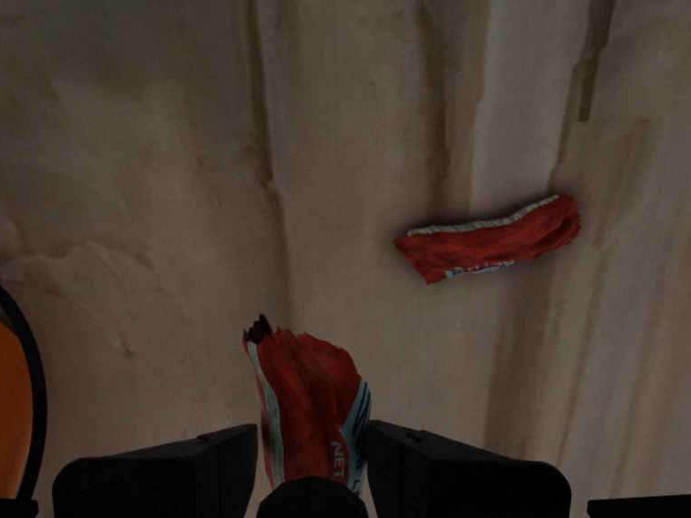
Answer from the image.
Looking at this photo, what's the depth of the red candy at pixel (x=294, y=422)? Give it in meters. Just the number.
=> 0.183
Estimate the camera's range to point (x=504, y=105). Give it in meters. Just the number.
=> 0.300
Quick one: depth of point (x=553, y=433)? Give it in meters. Just the number.
=> 0.413
Estimate the camera's range to point (x=367, y=263). Give it in meters. Just the number.
=> 0.342
Is point (x=614, y=362) further away from the camera than point (x=380, y=149)? Reply YES or NO.
=> YES.
is point (x=417, y=41) nearer to camera compared to point (x=340, y=375)
Reply YES or NO.
=> NO.
Straight-line distance, point (x=340, y=375) to the red candy at pixel (x=294, y=422)? Give it in meters. Just the number.
=> 0.019
